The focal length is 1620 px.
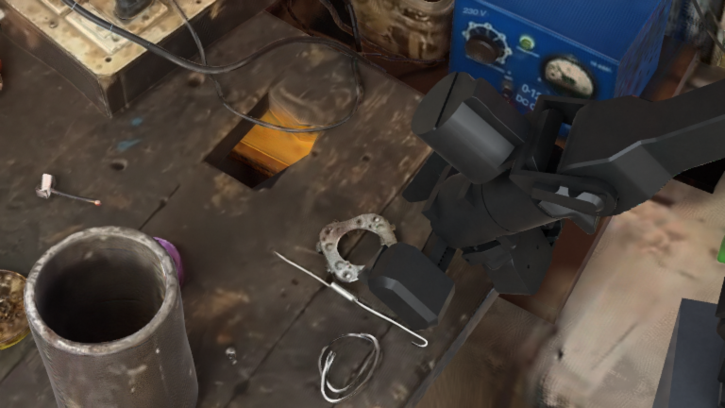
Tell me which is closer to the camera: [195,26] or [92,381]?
[92,381]

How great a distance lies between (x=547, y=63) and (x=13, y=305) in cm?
65.3

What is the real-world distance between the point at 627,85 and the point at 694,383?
51.5cm

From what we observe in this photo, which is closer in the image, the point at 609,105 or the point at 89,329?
the point at 609,105

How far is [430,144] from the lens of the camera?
1.140m

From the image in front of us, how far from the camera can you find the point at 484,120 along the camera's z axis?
112.8 cm

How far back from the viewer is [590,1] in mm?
1692

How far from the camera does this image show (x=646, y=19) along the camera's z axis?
1.679 m

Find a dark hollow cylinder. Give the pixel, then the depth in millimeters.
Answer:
(88, 354), 1132 millimeters

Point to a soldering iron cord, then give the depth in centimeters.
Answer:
(108, 25), 137.2 centimeters

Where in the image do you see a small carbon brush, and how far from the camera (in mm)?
(47,182), 1402 mm

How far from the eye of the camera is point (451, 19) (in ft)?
5.957

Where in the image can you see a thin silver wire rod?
[355,298]

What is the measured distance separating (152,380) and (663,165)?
0.398m

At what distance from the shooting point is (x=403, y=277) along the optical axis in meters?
1.198

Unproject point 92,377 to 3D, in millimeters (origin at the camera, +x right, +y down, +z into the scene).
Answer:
(-193, 124, 1156)

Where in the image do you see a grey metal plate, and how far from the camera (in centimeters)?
[330,253], 135.3 centimeters

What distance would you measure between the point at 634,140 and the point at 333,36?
84.3cm

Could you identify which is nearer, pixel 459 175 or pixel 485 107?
pixel 485 107

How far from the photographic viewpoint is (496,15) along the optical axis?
1694 mm

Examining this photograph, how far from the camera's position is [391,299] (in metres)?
1.208

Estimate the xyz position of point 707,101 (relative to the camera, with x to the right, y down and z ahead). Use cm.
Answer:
(22.4, -6.7, 105.3)
